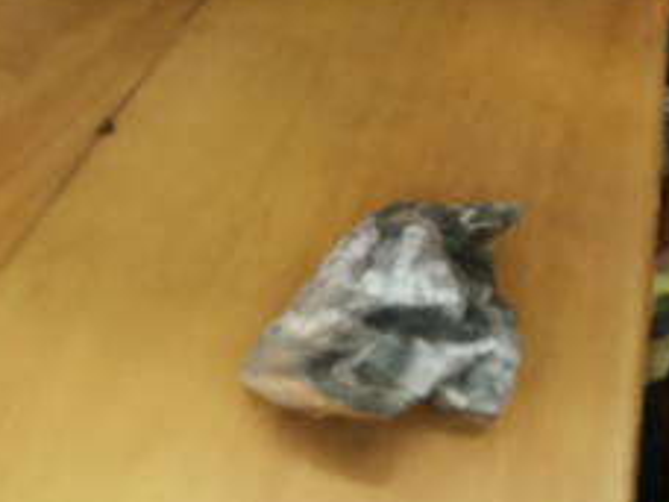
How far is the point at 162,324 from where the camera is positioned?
0.195 metres

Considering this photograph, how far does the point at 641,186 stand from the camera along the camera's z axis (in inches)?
8.58

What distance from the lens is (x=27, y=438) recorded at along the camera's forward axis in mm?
178

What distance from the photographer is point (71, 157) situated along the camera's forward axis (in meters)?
0.230

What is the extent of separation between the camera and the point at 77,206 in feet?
0.716

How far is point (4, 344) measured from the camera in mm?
193

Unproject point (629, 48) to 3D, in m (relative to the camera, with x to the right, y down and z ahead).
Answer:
(0.092, -0.063, 0.257)

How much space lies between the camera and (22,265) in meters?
0.207

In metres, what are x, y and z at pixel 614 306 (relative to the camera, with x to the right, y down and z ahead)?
(0.065, 0.013, 0.193)

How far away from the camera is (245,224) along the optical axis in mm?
213

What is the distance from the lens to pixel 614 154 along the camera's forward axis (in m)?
0.226

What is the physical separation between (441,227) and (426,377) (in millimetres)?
41

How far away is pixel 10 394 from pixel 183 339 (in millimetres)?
34

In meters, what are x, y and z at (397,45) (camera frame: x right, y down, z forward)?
(0.020, -0.061, 0.259)

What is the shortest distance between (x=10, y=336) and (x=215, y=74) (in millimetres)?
94
